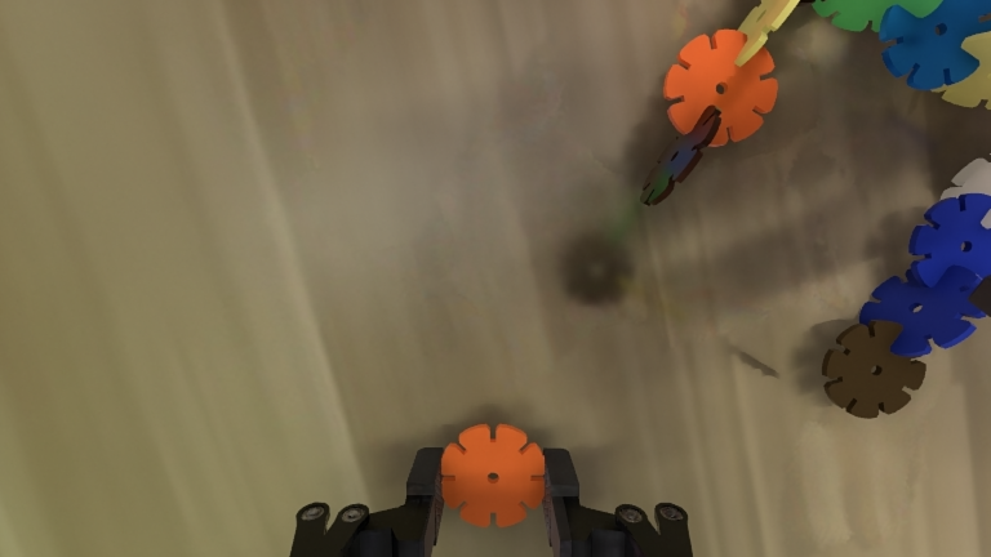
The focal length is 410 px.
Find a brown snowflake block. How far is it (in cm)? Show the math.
Location: (849, 392)
Edges: (827, 396), (897, 354)
Size in pixels = sqrt((897 - 827)^2 + (396 - 354)^2) = 82 px
Physical size ≈ 2.5 cm
Depth = focal length * physical size / size in pixels = 410 * 2.5 / 82 = 12.5 cm
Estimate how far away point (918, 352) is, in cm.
12.1
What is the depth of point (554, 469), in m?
0.114
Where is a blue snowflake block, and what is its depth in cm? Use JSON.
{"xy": [955, 26], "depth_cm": 11.8}
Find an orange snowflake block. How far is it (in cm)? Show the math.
Location: (483, 493)
Edges: (442, 475), (543, 475)
Size in pixels = 543 - 442 = 101 px
Physical size ≈ 3.0 cm
Depth = focal length * physical size / size in pixels = 410 * 3.0 / 101 = 12.2 cm
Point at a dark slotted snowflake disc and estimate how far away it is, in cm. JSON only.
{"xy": [661, 185], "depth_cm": 11.9}
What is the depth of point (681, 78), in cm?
11.9
